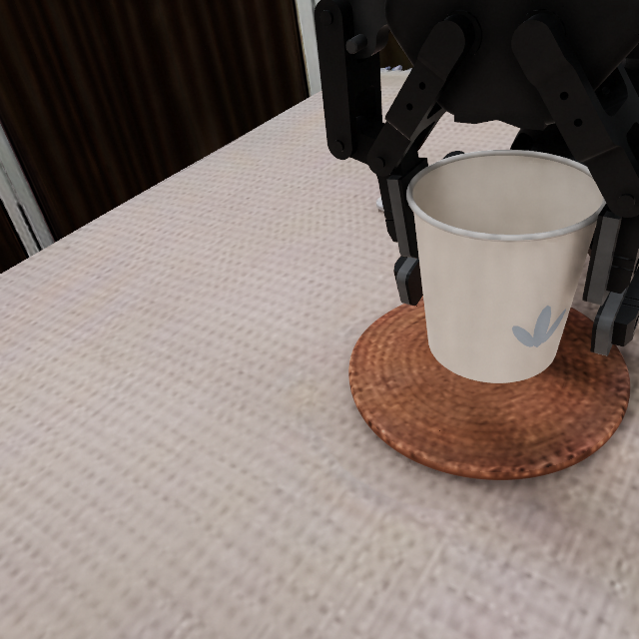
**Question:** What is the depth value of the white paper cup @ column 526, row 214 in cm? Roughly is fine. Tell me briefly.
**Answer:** 27 cm or so.

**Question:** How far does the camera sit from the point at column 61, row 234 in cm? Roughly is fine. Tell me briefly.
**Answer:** That's 112 cm.

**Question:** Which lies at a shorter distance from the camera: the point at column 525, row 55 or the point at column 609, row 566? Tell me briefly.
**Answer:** The point at column 525, row 55, it seems.

